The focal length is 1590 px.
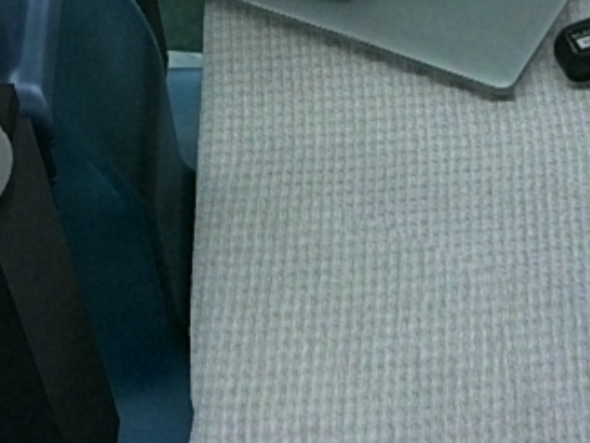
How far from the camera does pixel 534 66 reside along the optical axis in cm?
123.2

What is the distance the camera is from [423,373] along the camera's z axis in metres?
1.060

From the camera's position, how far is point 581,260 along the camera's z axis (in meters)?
1.109

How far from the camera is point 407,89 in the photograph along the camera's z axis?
1227mm

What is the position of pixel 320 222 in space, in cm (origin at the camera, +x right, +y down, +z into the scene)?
(1.8, 0.1, 114.9)

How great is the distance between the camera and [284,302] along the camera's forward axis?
1107 millimetres

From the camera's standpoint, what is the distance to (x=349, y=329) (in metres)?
1.088

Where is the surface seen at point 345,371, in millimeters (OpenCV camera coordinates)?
(34, 100, 1066)

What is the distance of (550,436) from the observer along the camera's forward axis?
1.021 metres

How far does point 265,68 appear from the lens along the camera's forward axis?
1.253 m

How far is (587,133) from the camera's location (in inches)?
46.61

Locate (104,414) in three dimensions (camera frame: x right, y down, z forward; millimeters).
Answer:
(-178, 180, 1504)
